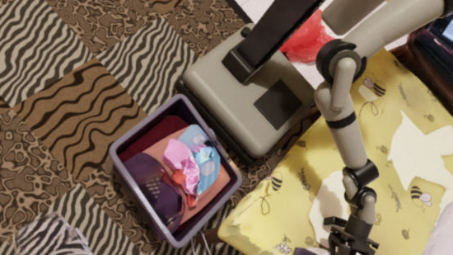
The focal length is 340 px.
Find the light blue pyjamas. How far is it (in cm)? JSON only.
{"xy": [207, 174], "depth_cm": 120.8}
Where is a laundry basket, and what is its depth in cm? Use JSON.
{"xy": [181, 102], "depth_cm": 126.5}
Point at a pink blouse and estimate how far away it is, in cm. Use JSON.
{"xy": [184, 163], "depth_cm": 114.6}
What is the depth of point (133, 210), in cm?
130.0
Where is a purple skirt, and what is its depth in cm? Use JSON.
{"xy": [170, 204], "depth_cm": 111.9}
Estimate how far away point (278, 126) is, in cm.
138.4
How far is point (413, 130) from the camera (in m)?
1.20
